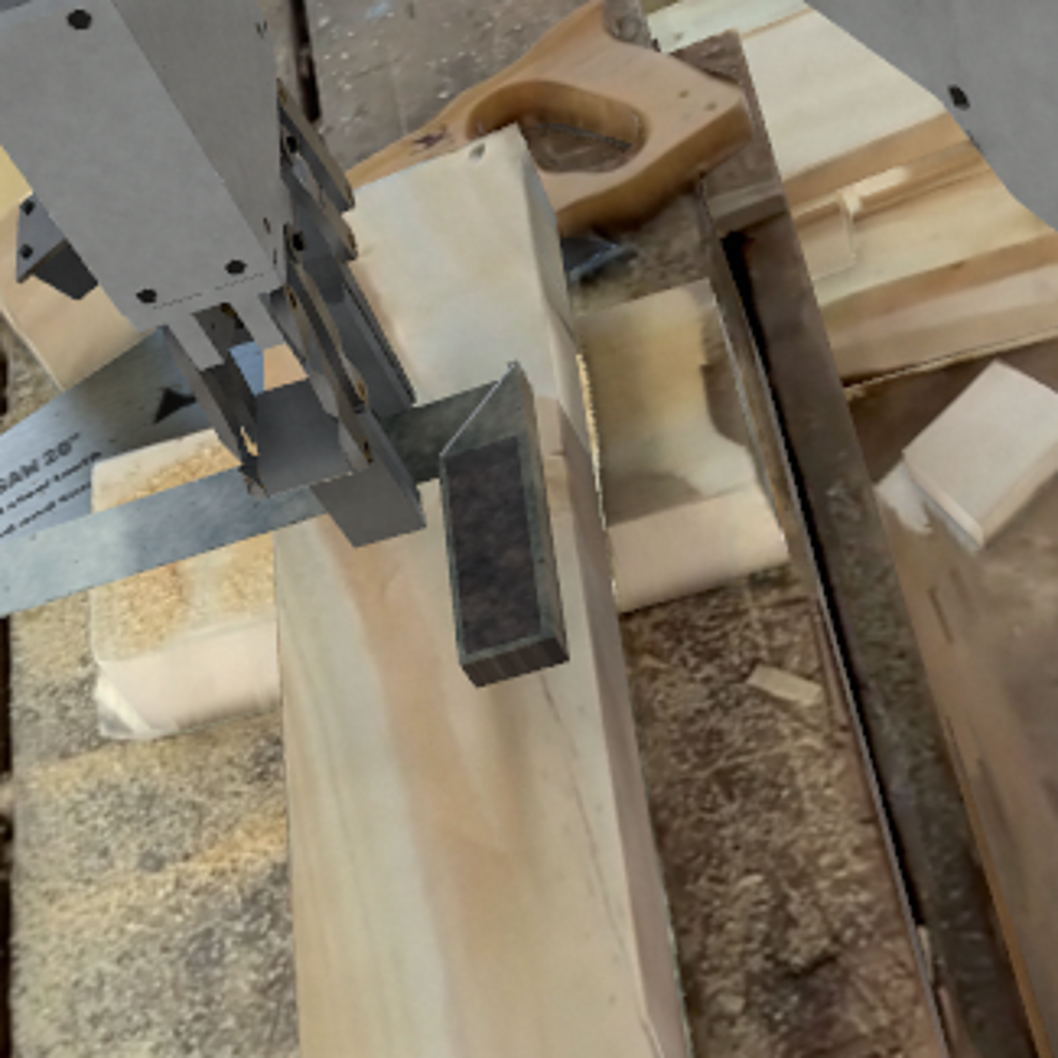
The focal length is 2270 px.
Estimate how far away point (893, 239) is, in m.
1.904
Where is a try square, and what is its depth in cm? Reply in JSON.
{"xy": [470, 444], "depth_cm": 64.2}
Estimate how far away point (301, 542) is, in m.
0.721
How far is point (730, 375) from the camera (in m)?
0.761
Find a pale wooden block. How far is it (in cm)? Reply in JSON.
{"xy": [668, 502], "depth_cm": 74.1}
